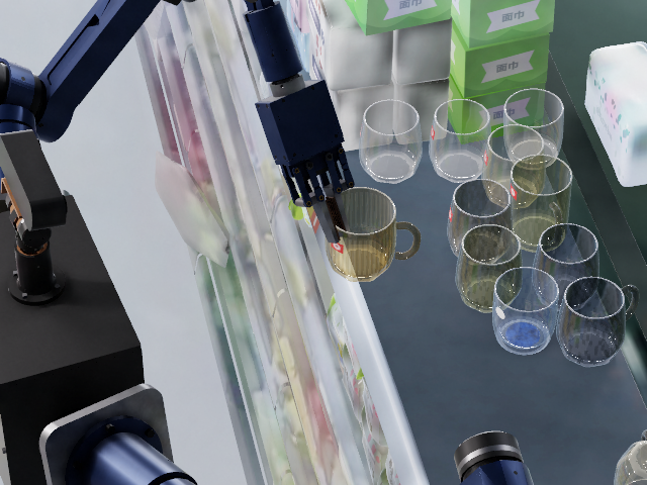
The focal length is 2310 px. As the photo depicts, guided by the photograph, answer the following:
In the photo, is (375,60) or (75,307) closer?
(75,307)

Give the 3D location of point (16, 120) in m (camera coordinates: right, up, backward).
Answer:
(-0.414, 0.165, -3.120)

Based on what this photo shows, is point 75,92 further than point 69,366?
Yes

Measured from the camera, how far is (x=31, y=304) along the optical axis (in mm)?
2830

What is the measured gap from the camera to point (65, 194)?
9.931 feet

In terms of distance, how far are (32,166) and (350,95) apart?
21.85 inches

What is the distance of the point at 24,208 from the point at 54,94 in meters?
0.50

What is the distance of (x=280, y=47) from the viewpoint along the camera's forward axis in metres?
2.77

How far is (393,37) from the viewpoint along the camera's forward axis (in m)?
3.09

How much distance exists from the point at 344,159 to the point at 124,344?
350mm

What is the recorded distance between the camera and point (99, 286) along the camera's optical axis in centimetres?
285.5

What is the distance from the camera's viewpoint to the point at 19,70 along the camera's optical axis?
315.9cm

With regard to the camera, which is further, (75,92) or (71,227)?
(75,92)

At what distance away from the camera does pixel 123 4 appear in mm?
3107

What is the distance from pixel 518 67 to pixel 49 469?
87.5cm

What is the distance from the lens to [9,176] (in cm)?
274.6

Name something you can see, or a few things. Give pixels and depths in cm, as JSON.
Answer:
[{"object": "clear glass cup", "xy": [389, 150], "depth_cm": 308.4}, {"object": "grey glass mug", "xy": [598, 321], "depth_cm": 282.8}, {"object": "blue-based glass", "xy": [516, 324], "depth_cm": 286.1}, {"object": "amber ribbed glass mug", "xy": [360, 253], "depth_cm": 284.5}]

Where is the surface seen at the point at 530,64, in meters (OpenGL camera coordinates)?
(0.280, 0.242, -3.132)
